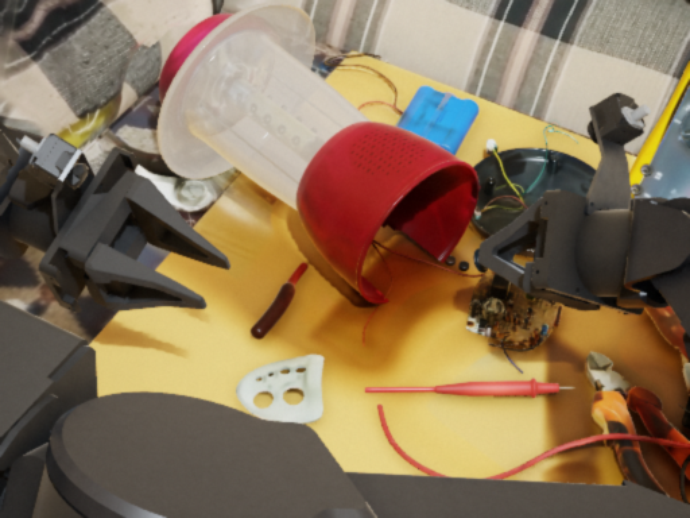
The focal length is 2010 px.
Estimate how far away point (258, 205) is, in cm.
156.2
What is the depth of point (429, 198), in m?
1.530
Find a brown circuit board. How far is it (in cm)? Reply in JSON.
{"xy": [530, 321], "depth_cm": 148.2}
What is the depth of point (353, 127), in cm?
147.2
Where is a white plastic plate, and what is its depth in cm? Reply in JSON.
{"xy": [309, 382], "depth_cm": 141.5}
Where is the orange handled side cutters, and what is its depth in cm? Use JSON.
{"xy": [613, 385], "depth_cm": 142.9}
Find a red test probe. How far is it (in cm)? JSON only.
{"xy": [530, 390], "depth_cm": 142.4}
